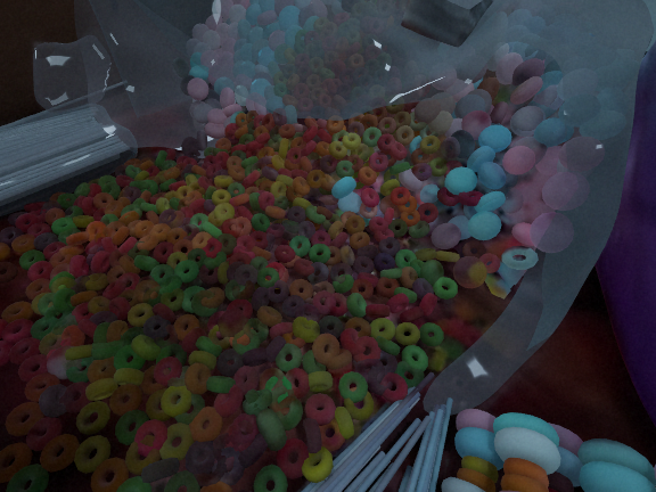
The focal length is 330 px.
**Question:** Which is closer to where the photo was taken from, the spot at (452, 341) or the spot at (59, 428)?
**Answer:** the spot at (59, 428)

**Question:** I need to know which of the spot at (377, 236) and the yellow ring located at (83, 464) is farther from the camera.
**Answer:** the spot at (377, 236)

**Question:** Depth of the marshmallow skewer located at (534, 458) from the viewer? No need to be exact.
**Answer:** 0.16 metres

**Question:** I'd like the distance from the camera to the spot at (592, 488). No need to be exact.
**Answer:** 0.16 metres

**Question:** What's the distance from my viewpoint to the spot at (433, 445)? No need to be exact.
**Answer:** 0.18 metres

